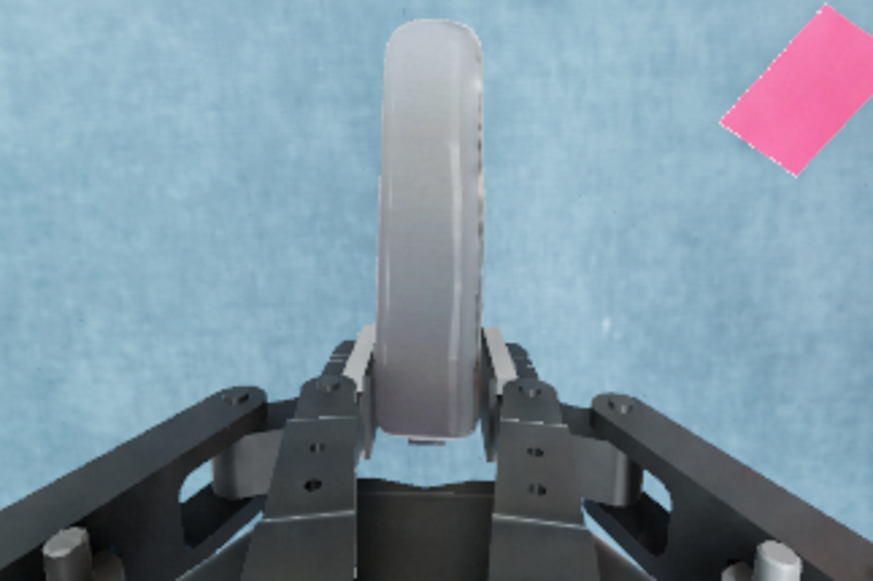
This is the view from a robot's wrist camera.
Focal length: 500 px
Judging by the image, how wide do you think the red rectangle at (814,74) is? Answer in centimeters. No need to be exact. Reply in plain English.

The width of the red rectangle at (814,74) is 4 centimeters.

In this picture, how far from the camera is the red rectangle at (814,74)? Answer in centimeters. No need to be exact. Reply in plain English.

From the lens, the red rectangle at (814,74) is about 23 centimeters away.

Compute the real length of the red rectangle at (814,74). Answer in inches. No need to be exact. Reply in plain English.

In the real world, the longest dimension of the red rectangle at (814,74) is about 3 inches.

